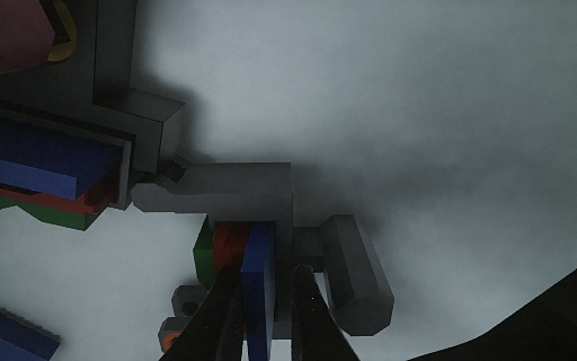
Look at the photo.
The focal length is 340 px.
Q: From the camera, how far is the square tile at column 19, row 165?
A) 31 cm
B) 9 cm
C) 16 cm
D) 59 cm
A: B
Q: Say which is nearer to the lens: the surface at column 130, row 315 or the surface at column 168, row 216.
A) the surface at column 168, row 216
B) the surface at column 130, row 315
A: A
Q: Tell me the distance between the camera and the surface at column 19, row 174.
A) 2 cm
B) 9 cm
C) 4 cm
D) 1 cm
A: B
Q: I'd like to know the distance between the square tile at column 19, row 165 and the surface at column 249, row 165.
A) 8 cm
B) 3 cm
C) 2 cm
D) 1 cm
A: A
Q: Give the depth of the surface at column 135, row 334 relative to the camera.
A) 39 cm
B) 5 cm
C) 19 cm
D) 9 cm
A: C
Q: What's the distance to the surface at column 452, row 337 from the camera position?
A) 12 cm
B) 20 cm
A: B
